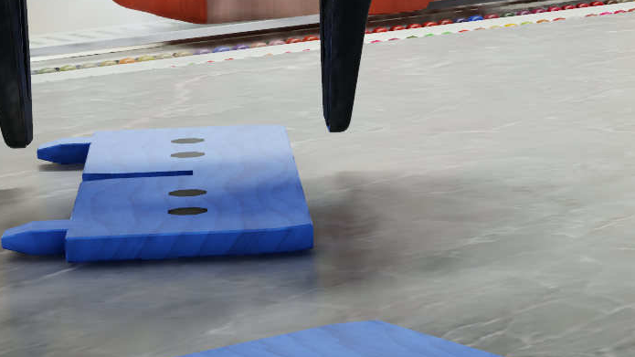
* **closest to lens, point <26, 151> or point <68, 75>:** Point <26, 151>.
* **the blue panel at pixel <120, 208> distance from viewpoint:** 45.1 centimetres.
* **nearest pick (point <251, 31>, point <594, 175>):** Point <594, 175>.
* **viewer distance to point <430, 86>:** 65.2 centimetres.
* **measured depth of point <13, 164>:** 54.3 centimetres.
* **camera-to-point <606, 217> distance:** 45.3 centimetres.
* **Distance (the blue panel at pixel <120, 208>, point <68, 75>):** 29.3 centimetres.
* **real distance point <26, 151> to point <606, 217>:** 17.3 centimetres.
